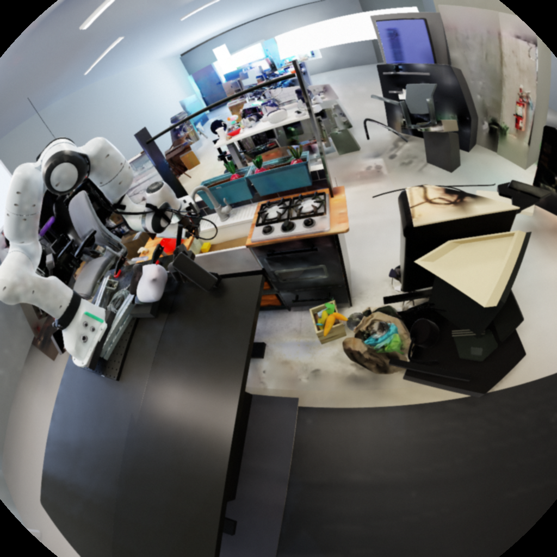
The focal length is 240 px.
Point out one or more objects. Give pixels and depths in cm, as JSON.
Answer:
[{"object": "teal planter", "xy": [282, 171], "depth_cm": 90.4}]

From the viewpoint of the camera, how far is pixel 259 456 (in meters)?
0.929

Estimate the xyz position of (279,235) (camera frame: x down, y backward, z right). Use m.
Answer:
(-0.158, -0.883, 0.005)

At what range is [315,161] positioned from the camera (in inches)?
91.85

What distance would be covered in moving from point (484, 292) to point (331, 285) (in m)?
0.668

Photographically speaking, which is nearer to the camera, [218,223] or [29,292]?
[29,292]

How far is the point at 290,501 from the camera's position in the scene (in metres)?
0.752

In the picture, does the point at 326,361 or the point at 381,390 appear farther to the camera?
the point at 326,361

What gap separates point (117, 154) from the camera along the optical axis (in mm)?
480

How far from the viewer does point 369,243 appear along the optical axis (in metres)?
1.452

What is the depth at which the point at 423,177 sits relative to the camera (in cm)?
164.7

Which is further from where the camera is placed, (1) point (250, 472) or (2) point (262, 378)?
(2) point (262, 378)

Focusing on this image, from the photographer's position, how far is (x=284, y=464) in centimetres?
87.5

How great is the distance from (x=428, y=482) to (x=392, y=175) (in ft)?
6.826

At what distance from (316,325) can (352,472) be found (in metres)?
0.714

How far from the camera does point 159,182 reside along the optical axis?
720 millimetres

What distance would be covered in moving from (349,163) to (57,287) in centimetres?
234.5

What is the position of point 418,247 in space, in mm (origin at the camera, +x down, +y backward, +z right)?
(-116, -817, 529)
